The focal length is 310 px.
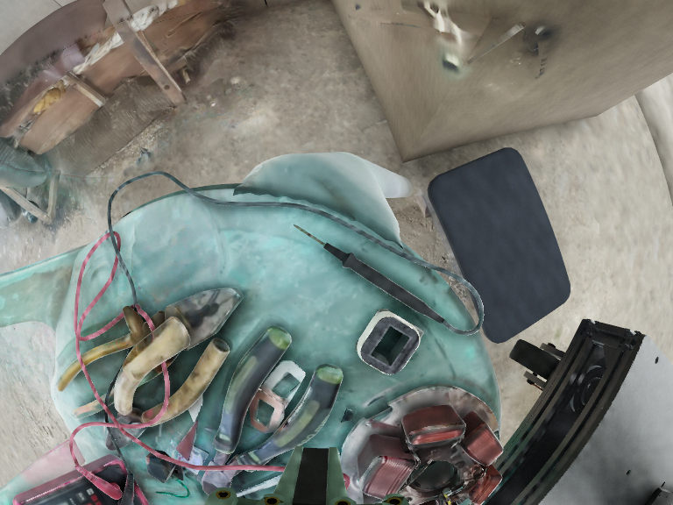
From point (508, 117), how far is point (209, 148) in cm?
61.8

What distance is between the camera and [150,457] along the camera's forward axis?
0.591 ft

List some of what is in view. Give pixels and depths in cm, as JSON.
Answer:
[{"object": "black probe", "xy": [364, 270], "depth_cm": 18.3}, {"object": "beige curved tubes", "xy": [166, 339], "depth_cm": 16.9}]

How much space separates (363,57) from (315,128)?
20.0cm

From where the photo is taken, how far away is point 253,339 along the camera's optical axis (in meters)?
0.19

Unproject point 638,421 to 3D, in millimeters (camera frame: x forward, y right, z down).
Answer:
(243, 420, 235)

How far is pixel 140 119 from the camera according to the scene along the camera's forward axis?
612 mm

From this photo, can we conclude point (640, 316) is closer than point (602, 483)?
No

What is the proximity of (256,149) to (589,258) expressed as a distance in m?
0.85

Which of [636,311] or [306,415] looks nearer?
[306,415]

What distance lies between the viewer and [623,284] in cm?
61.5

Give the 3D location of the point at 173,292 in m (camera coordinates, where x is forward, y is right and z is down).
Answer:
(0.194, -0.113, 0.027)

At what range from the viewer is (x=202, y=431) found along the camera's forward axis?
7.59 inches

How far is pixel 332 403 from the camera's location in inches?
6.93

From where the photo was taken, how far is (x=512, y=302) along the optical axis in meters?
0.54

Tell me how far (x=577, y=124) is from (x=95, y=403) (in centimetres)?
106.7

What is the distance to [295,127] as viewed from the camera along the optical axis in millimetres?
627

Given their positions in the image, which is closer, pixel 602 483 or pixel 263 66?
pixel 602 483
